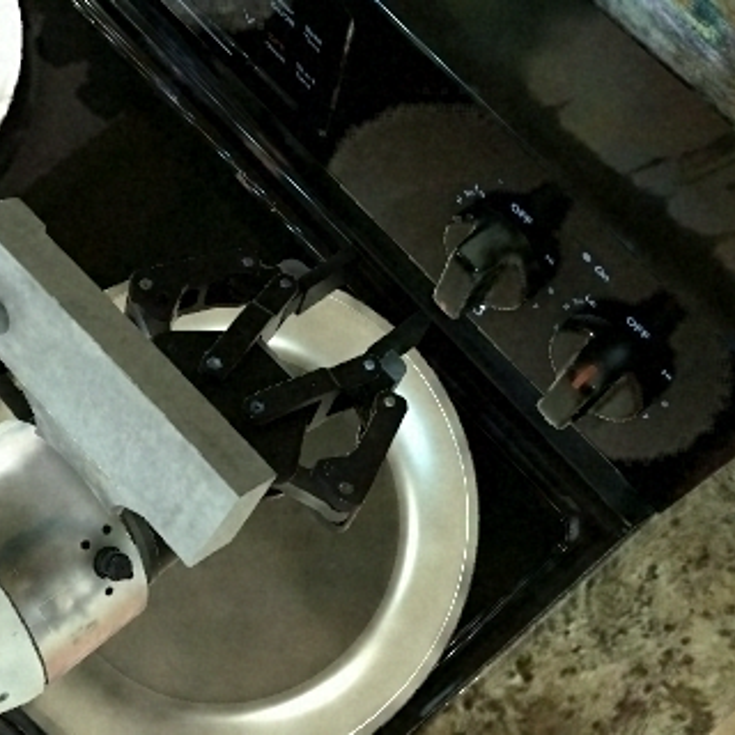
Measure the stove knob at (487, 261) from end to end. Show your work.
Actual size ≈ 4.0 cm
Edges: (448, 261), (536, 261)
Size in the image = 536 − 448 = 88 px
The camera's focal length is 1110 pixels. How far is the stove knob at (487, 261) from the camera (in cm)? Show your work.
Distance from the camera = focal length × actual size / size in the image = 1110 × 4.0 / 88 = 50.5 cm
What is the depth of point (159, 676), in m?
0.682
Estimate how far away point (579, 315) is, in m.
0.504
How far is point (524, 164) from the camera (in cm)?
48.1
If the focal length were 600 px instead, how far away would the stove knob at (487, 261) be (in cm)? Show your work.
Distance from the camera = focal length × actual size / size in the image = 600 × 4.0 / 88 = 27.3 cm
